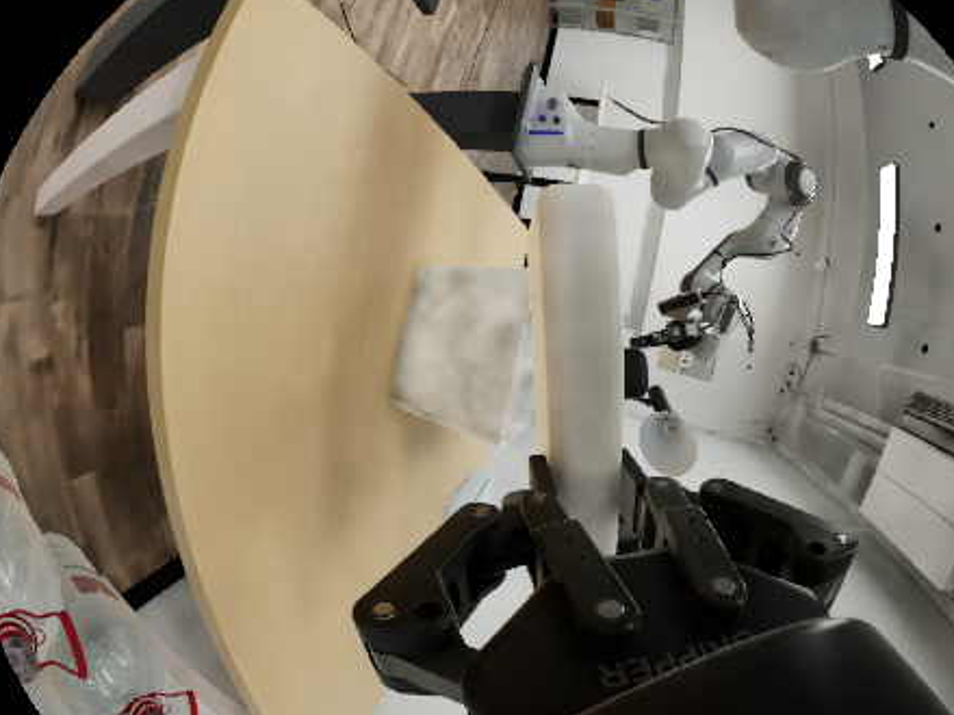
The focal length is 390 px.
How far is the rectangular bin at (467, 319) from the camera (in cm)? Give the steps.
True size: about 19.9 cm
Opposite edges: (463, 266), (463, 433)
Size in pixels = 433 - 266 = 167 px
Depth = focal length * true size / size in pixels = 390 * 19.9 / 167 = 46.5 cm
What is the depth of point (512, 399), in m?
0.724
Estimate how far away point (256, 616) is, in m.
0.265
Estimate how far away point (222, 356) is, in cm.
20.2
